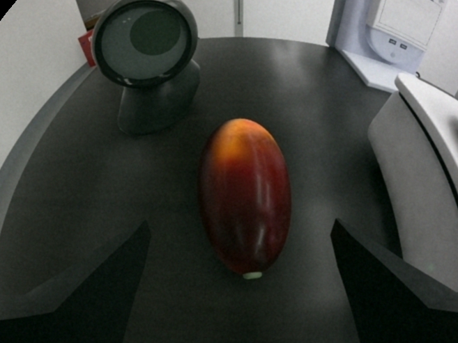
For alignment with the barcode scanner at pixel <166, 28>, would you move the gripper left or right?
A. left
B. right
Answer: A
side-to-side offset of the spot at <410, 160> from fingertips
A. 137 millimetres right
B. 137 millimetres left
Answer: A
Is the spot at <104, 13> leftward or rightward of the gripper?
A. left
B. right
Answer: A
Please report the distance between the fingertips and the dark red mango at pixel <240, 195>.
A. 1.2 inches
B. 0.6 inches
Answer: A
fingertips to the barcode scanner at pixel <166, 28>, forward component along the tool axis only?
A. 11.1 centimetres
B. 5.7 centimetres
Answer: A
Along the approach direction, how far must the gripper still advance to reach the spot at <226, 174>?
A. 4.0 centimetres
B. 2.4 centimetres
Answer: A
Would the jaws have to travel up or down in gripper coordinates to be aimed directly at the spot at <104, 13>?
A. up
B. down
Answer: A
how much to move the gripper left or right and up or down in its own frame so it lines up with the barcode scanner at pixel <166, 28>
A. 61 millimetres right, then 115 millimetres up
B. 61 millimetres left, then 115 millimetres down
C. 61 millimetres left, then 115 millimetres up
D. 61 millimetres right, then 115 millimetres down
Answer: C
